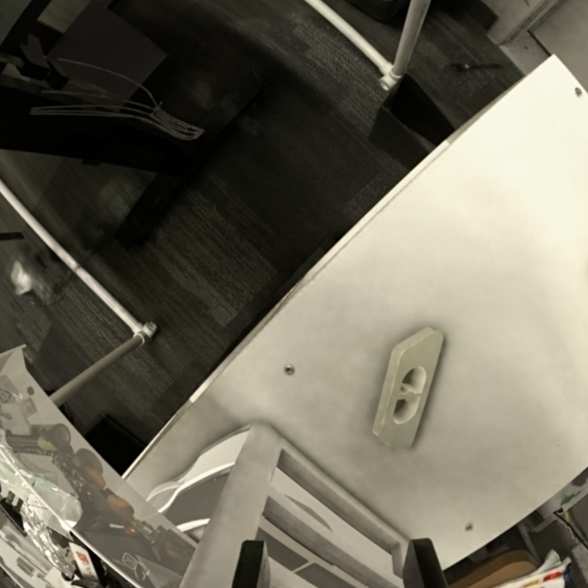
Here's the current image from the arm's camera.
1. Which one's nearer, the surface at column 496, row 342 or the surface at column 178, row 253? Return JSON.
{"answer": "surface at column 496, row 342"}
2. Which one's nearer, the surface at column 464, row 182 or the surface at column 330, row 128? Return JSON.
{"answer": "surface at column 464, row 182"}
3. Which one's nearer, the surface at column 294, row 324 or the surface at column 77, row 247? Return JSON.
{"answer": "surface at column 294, row 324"}
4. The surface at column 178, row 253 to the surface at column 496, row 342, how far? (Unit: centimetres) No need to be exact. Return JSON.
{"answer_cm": 99}
